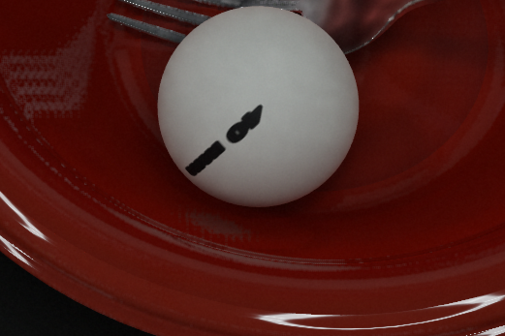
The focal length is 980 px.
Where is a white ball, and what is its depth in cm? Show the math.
Pixel: (259, 76)
Endpoints: (258, 6), (258, 207)
Span in pixels = 207 - 6 = 201 px
Actual span ~ 3.8 cm
Distance from the camera = focal length * actual span / span in pixels = 980 * 3.8 / 201 = 18.5 cm
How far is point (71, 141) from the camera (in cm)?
18.4
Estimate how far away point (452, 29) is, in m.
0.230
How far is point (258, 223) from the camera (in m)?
0.195
